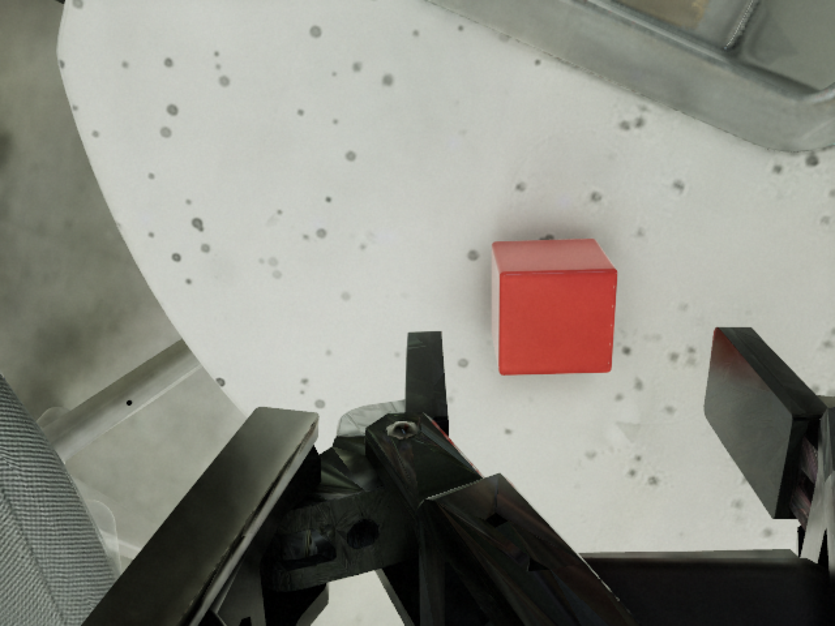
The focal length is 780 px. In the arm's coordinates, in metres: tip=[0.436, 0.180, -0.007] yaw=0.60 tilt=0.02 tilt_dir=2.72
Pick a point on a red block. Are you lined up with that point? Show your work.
Red block: at (544, 324)
Where the gripper would land: (549, 306)
Gap right in the picture: about -0.001 m
Gap up in the picture: about -0.005 m
Picture right, in the arm's axes = (cos(yaw), sin(yaw)) = (cos(0.60), sin(0.60)) = (0.825, 0.565)
Picture up, in the arm's axes = (-sin(yaw), cos(yaw)) = (-0.565, 0.825)
Move = gap right * picture right + gap up * picture up = -0.001 * (0.825, 0.565) + (-0.005) * (-0.565, 0.825) = (0.002, -0.005) m
Goal = tip + move = (0.436, 0.180) + (0.002, -0.005) = (0.438, 0.175) m
Length of the move = sqrt(0.002^2 + (-0.005)^2) = 0.005 m
Lined up (within 0.02 m)? 0.005 < 0.02, so yes
